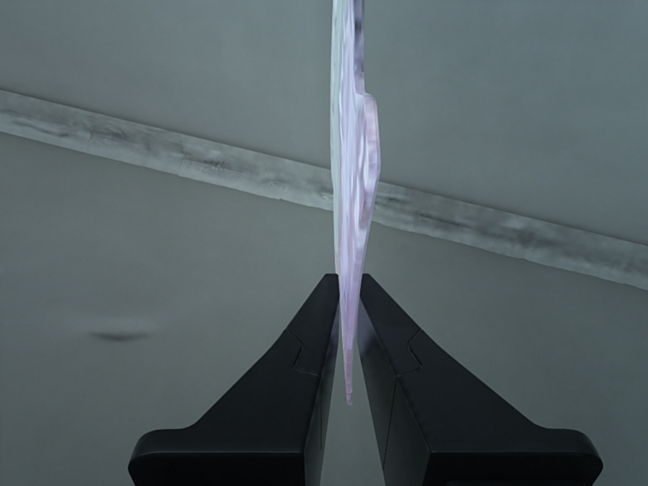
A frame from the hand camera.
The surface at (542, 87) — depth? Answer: Approximately 23.0 cm.
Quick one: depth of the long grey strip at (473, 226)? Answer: Approximately 32.0 cm.
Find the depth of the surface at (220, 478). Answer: Approximately 8.4 cm.
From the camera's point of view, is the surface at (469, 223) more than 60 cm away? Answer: No.
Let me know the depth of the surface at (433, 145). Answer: Approximately 27.9 cm.
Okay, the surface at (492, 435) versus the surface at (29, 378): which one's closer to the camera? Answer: The surface at (492, 435).
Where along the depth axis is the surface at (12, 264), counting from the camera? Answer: Approximately 30.4 cm.
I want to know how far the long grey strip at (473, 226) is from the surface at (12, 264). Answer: Approximately 28.2 cm.
